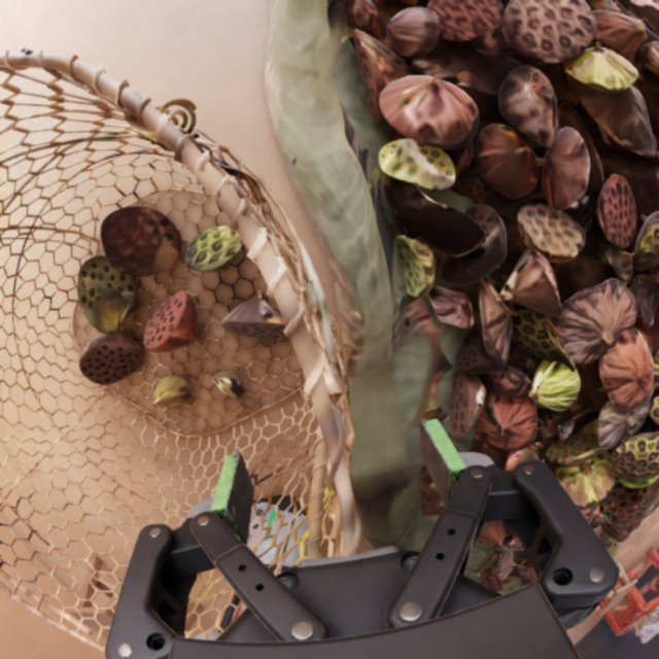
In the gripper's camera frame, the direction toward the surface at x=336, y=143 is up.
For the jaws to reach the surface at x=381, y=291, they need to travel 7.8 cm right, 2.9 cm up and 24.2 cm forward.
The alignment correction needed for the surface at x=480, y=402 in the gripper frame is 23.4 cm right and 12.9 cm down.
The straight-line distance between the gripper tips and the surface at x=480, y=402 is 35.8 cm.
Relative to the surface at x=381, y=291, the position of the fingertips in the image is lower.
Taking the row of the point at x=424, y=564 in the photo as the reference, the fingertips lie above it.
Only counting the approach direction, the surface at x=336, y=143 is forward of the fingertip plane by 23.9 cm.
